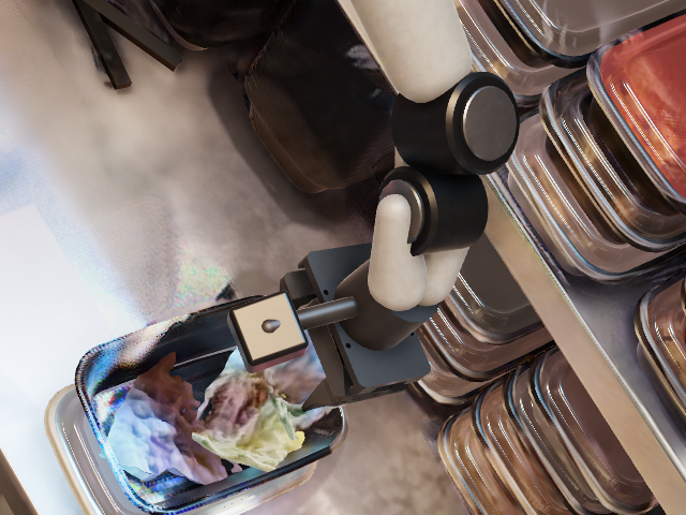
I wonder if the spot at (259, 220) is further away from the camera than the spot at (548, 236). (Y/N)
=> Y
Could you check which is nearer to the camera, the spot at (319, 126) or the spot at (625, 273)?
=> spot at (625, 273)
Which has more distance from the camera: the spot at (500, 137) or the spot at (12, 270)?
=> spot at (12, 270)
Find the distance between the spot at (48, 162) and the camera. (Unit: feet)
=> 4.7
